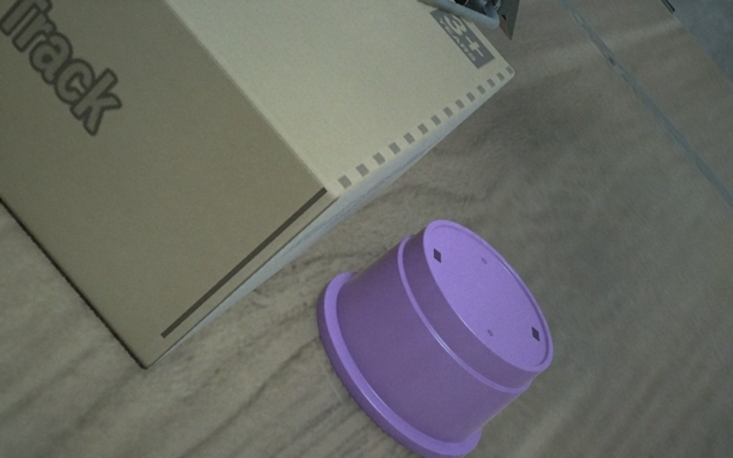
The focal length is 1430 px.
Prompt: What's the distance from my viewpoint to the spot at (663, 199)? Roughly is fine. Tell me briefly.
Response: Looks like 66 cm.

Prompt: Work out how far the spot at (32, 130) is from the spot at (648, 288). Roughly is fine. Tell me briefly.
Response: About 33 cm.

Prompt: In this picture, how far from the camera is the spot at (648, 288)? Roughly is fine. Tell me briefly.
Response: Somewhere near 56 cm.

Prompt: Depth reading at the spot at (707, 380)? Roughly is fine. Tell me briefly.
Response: Maybe 55 cm.

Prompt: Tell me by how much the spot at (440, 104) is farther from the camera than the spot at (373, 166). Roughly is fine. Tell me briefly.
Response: Around 5 cm deeper.

